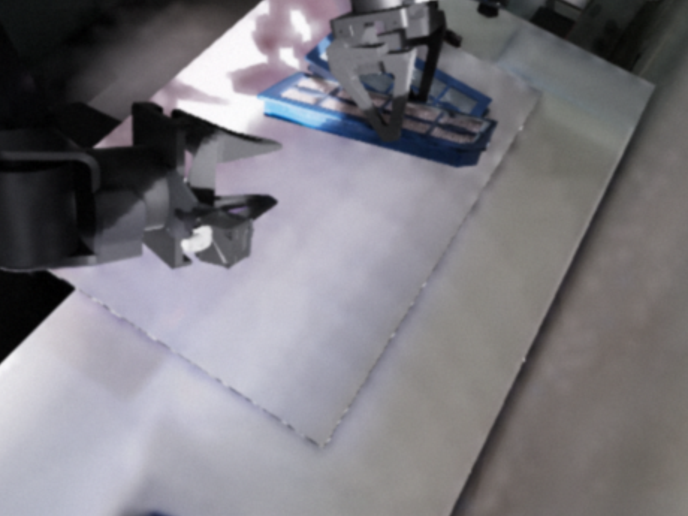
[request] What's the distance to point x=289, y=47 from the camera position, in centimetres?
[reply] 70.4
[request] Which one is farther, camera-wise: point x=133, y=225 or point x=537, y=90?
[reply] point x=537, y=90
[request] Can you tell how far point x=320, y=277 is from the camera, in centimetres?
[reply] 55.9
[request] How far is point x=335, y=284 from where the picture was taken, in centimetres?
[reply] 55.7
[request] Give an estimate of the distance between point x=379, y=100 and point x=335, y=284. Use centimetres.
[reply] 18.2
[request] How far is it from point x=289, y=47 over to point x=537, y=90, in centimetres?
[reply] 31.8
